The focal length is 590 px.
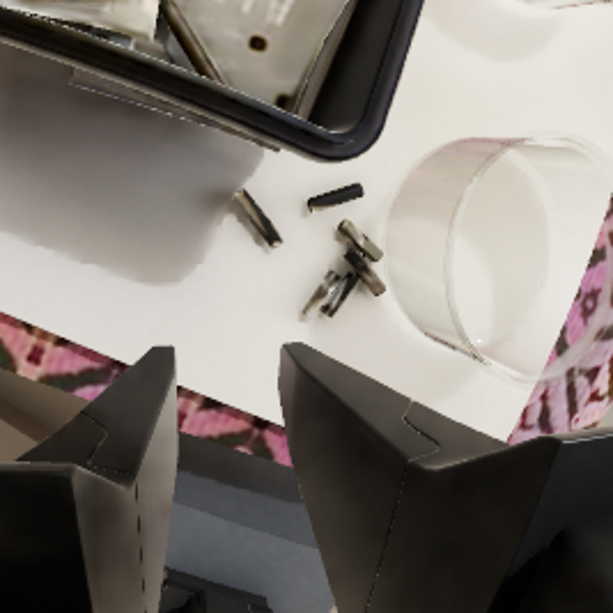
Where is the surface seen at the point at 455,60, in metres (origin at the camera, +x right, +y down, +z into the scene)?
(0.069, -0.105, 0.238)

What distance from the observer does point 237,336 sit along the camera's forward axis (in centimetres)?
23.9

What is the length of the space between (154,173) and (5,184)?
0.060m

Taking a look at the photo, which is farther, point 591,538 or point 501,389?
point 501,389

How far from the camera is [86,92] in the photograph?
0.676 ft

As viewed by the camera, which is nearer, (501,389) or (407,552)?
(407,552)

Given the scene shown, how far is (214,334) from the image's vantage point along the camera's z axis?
0.236 m

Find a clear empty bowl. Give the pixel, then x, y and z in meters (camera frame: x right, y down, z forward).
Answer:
(565, 228), at (0.120, -0.035, 0.254)

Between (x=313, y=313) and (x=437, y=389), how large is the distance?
7.2 cm

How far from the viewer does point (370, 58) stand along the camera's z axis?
161 mm

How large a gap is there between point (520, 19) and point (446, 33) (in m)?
0.042

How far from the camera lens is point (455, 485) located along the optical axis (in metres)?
0.054

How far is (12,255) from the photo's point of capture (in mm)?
211

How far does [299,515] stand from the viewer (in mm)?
324

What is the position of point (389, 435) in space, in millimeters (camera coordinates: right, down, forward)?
(10, 15, 70)

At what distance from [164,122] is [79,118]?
0.033 metres

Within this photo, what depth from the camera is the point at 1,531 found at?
0.034 meters
